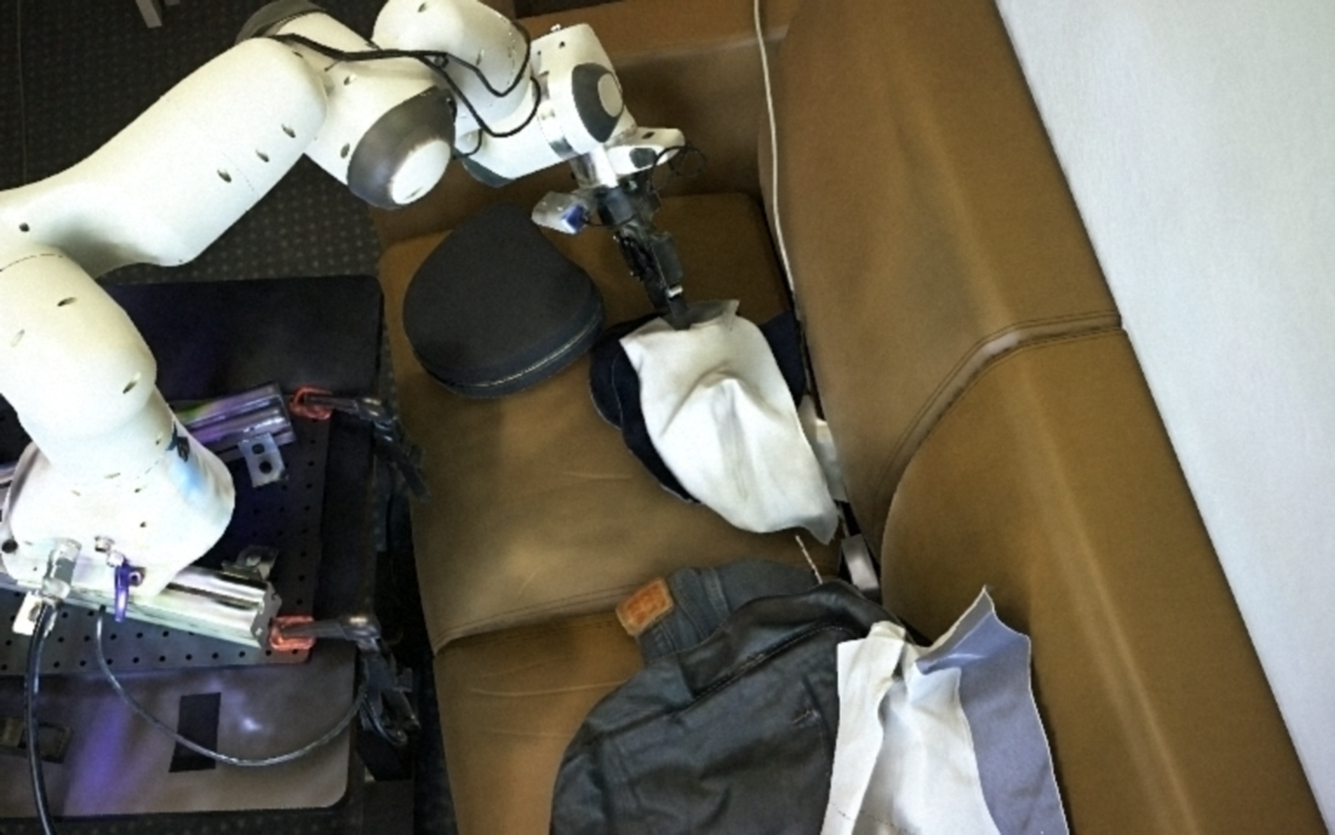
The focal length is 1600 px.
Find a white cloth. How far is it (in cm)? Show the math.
Position in the image: (704, 380)
Edges: (662, 317), (802, 526)
Apparent span = √((802 - 662)² + (526 - 317)²) = 252 px
True span ≈ 30.4 cm
Distance = focal length · true span / apparent span = 1600 · 30.4 / 252 = 193.0 cm
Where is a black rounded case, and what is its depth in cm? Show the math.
Position in the image: (470, 327)
Edges: (433, 376), (558, 250)
Apparent span = √((558 - 433)² + (376 - 250)²) = 177 px
True span ≈ 21.8 cm
Distance = focal length · true span / apparent span = 1600 · 21.8 / 177 = 197.1 cm
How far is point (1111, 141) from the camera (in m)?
1.49
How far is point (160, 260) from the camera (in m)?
1.28
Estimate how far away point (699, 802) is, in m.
1.61
